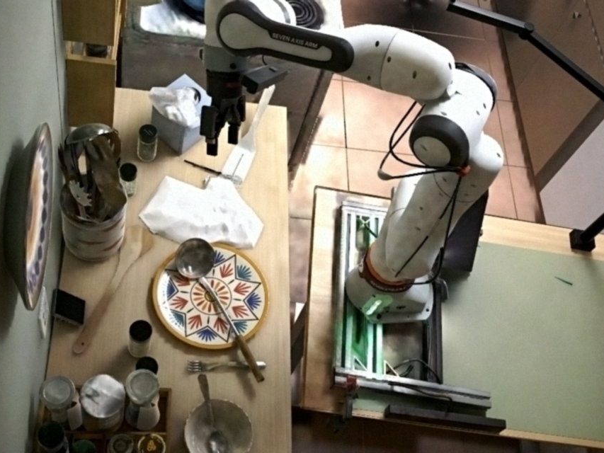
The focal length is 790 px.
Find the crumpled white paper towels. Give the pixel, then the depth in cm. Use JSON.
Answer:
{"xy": [180, 211], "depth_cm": 190.4}

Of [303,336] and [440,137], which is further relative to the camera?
[303,336]

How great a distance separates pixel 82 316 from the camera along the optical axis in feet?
5.707

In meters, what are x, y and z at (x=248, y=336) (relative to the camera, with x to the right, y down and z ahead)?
(-0.120, 0.250, 1.799)

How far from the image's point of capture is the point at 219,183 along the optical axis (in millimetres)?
1962

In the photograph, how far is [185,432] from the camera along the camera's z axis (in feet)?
5.349

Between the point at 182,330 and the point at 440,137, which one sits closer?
the point at 440,137

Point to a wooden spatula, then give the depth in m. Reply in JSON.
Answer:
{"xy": [142, 241], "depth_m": 1.875}

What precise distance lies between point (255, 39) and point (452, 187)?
1.482 ft

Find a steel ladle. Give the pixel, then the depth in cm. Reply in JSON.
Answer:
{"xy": [200, 257], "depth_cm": 187.0}

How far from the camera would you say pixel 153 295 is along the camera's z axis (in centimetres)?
179.8

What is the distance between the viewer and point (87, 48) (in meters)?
1.584

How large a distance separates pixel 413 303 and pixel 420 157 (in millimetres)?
604

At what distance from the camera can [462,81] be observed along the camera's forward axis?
1.405 meters

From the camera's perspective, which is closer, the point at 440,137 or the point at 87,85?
the point at 440,137

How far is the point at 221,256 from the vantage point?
6.208 ft

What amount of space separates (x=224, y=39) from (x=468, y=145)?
1.528 feet

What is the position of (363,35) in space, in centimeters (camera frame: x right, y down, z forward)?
(10.6, -32.9, 137.2)

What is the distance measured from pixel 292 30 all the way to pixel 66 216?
65.3cm

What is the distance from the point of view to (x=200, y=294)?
1837 millimetres
